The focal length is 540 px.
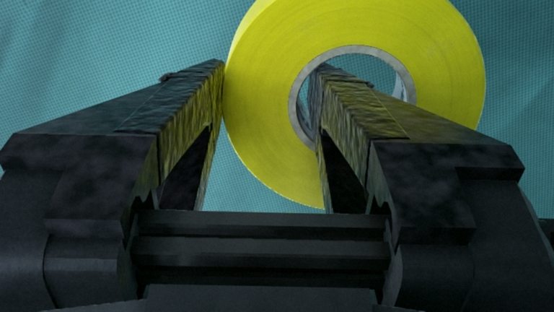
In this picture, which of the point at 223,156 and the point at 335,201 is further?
the point at 223,156

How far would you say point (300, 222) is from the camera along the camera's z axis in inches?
3.79

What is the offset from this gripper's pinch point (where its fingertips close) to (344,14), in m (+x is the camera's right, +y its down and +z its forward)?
(0.021, -0.012, -0.025)

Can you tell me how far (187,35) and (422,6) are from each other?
125 mm

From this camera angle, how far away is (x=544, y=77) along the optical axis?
251mm

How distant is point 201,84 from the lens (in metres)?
0.13

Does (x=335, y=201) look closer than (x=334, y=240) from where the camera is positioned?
No

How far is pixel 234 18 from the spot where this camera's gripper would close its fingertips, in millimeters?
76

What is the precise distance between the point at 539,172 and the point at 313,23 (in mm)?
191

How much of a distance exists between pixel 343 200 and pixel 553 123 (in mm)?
176

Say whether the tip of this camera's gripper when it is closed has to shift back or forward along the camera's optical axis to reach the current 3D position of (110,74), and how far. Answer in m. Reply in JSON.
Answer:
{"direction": "forward", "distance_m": 0.080}

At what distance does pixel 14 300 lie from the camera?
0.273ft

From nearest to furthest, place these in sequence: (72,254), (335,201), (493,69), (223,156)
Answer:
(72,254), (335,201), (493,69), (223,156)

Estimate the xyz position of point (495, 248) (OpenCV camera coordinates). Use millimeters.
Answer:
(33, 14, 82)

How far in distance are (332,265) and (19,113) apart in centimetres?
21.5

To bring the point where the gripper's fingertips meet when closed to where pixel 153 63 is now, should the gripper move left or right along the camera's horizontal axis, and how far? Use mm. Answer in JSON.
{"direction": "left", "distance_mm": 53}

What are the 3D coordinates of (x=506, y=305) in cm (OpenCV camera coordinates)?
(3.6, 2.3, 8.4)

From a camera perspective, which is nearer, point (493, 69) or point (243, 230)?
point (243, 230)

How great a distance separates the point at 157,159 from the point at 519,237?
0.205ft

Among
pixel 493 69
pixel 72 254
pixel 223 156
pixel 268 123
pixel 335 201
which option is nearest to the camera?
pixel 72 254

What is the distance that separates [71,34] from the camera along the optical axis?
0.24 meters

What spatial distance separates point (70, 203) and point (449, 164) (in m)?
0.06

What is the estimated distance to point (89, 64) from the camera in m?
0.24

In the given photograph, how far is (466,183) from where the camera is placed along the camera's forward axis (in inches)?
3.63

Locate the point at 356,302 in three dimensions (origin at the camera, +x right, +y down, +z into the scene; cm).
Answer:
(0.9, 1.7, 6.1)

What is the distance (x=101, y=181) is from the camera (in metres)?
0.09

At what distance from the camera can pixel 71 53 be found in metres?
0.24
